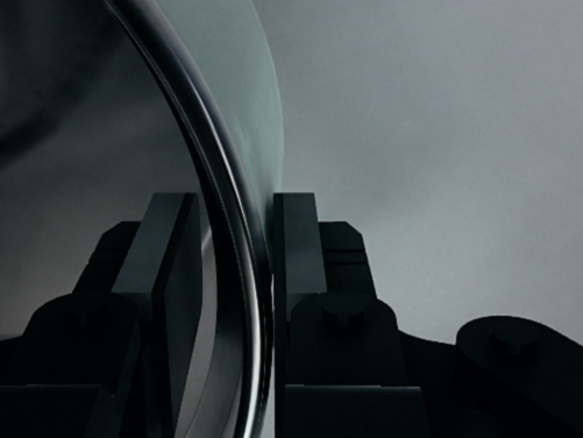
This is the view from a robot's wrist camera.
[request] From this vantage point, how far off is point (500, 170)?
[reply] I'd estimate 27.3 centimeters.
[request] Which lies at the greater depth: point (502, 91) or point (177, 320)?
[reply] It's point (502, 91).
[request] Point (362, 432) vs point (292, 211), which is nearer the lens?
[reply] Point (362, 432), it seems.
[request] Depth to point (101, 373), please.
[reply] Around 8.4 centimeters.
[request] Would you say point (239, 146) sits under 20 centimeters away from the camera?
[reply] yes
[request] How much is the distance from point (239, 146) to point (177, 320)?
[reply] I'd say 2.5 centimeters.
